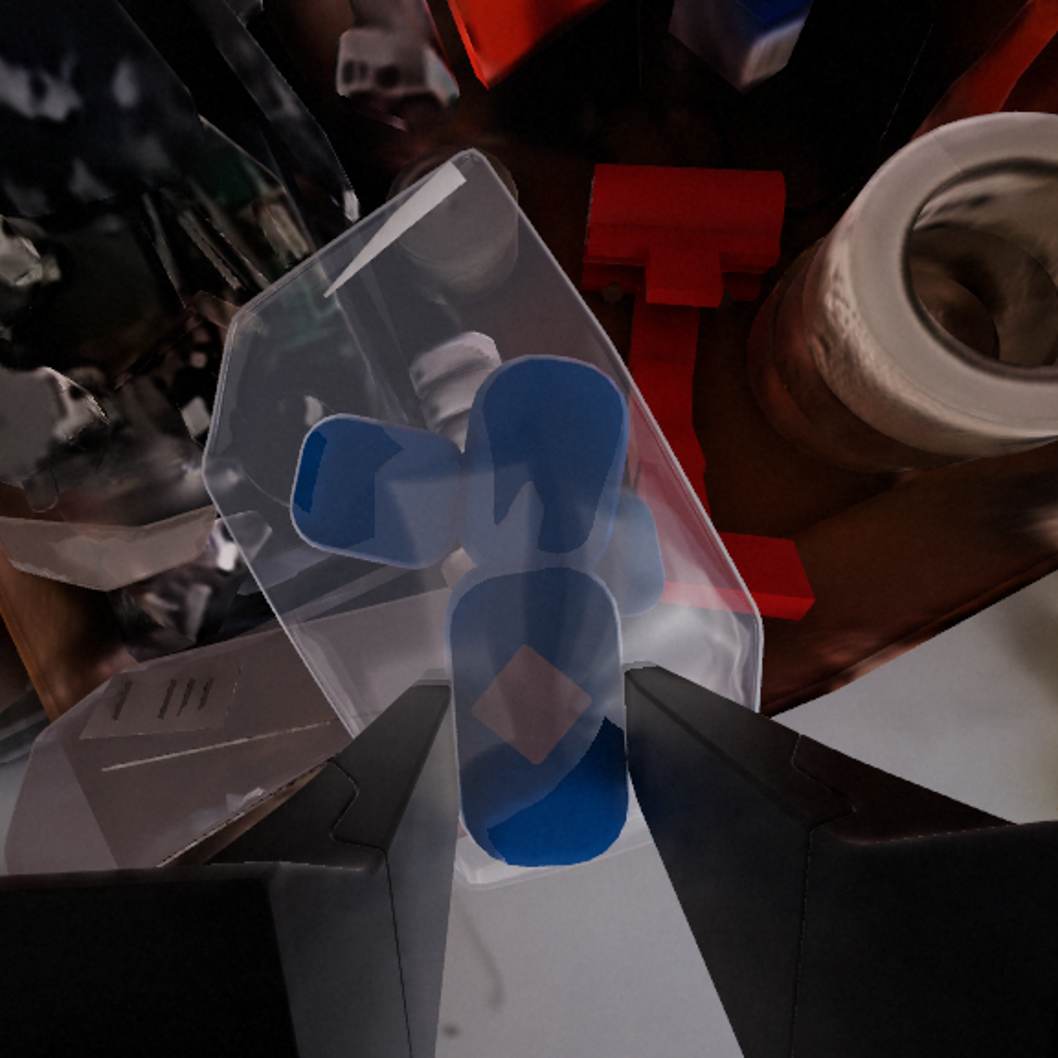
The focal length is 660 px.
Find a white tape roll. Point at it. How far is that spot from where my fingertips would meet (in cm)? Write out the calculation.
Where the fingertips would meet: pixel (519, 696), depth ≈ 10.8 cm
White tape roll: pixel (967, 410), depth ≈ 14.2 cm
Ahead = object depth − fingertip depth = 14.2 − 10.8 = 3.4 cm
Right of the fingertips ≈ 10.0 cm
Down from the fingertips ≈ -5.2 cm
Straight-line distance = √(ahead² + right² + down²) = √(3.4² + 10.0² + (-5.2)²) = 11.8 cm
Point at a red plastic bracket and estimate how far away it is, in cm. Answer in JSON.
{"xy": [669, 237], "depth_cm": 20.3}
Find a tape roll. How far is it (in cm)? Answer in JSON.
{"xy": [961, 259], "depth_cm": 18.5}
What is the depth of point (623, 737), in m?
0.098
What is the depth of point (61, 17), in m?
0.136
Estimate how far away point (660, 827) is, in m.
0.087
